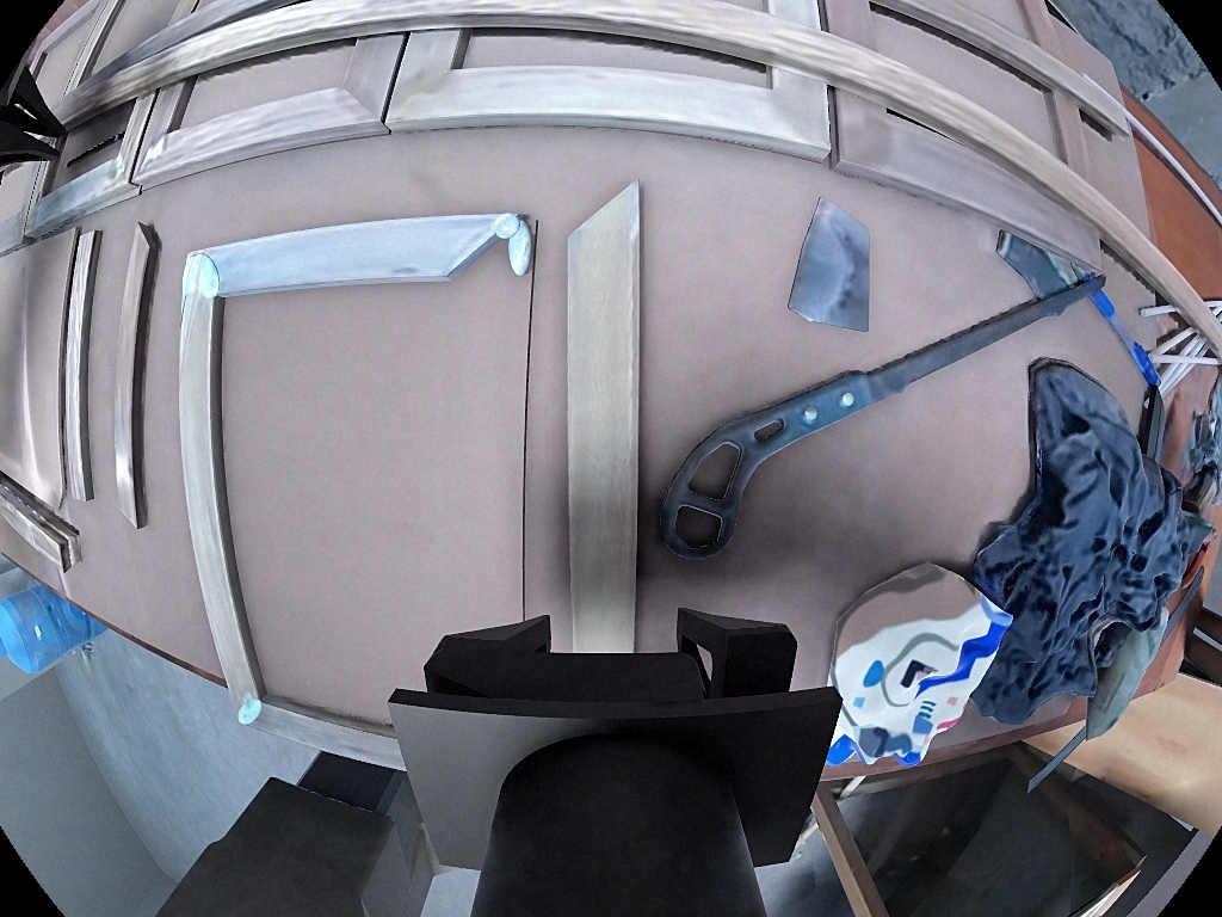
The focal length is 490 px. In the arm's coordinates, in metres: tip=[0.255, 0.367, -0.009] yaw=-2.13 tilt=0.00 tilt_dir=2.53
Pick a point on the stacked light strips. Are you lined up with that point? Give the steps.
Stacked light strips: at (65, 565)
Where the gripper would land: (613, 606)
Offset right in the image ≈ -0.443 m
Offset up in the image ≈ -0.018 m (as if seen from straight overhead; perspective puts the point's pixel above the landing spot)
Image right, in the arm's axes = (cos(yaw), sin(yaw)) = (cos(-2.13), sin(-2.13)) = (-0.531, -0.848)
Image up, in the arm's axes = (-sin(yaw), cos(yaw)) = (0.848, -0.531)
Move = offset right · image right + offset up · image up = -0.443 · (-0.531, -0.848) + (-0.018) · (0.848, -0.531) = (0.220, 0.385) m
Target = tip + move = (0.255, 0.367) + (0.220, 0.385) = (0.475, 0.752) m
Length of the move = √(0.220² + 0.385²) = 0.443 m
Lined up (within 0.02 m)? 0.443 ≥ 0.02, so no
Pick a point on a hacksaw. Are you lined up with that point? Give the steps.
Hacksaw: at (803, 412)
Where the gripper would land: (613, 606)
Offset right in the image ≈ 0.085 m
Offset up in the image ≈ 0.087 m
Image right, in the arm's axes = (cos(yaw), sin(yaw)) = (cos(-2.13), sin(-2.13)) = (-0.531, -0.848)
Image up, in the arm's axes = (-sin(yaw), cos(yaw)) = (0.848, -0.531)
Move = offset right · image right + offset up · image up = 0.085 · (-0.531, -0.848) + 0.087 · (0.848, -0.531) = (0.029, -0.118) m
Target = tip + move = (0.255, 0.367) + (0.029, -0.118) = (0.284, 0.249) m
Length of the move = √(0.029² + (-0.118)²) = 0.122 m
Lined up (within 0.02 m)? 0.122 ≥ 0.02, so no
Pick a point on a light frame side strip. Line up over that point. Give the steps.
Light frame side strip: at (591, 247)
Where the gripper would land: (613, 606)
Offset right in the image ≈ -0.010 m
Offset up in the image ≈ 0.157 m
Image right, in the arm's axes = (cos(yaw), sin(yaw)) = (cos(-2.13), sin(-2.13)) = (-0.531, -0.848)
Image up, in the arm's axes = (-sin(yaw), cos(yaw)) = (0.848, -0.531)
Move = offset right · image right + offset up · image up = -0.010 · (-0.531, -0.848) + 0.157 · (0.848, -0.531) = (0.138, -0.075) m
Target = tip + move = (0.255, 0.367) + (0.138, -0.075) = (0.393, 0.292) m
Length of the move = √(0.138² + (-0.075)²) = 0.157 m
Lined up already (within 0.02 m)? 0.157 ≥ 0.02, so no
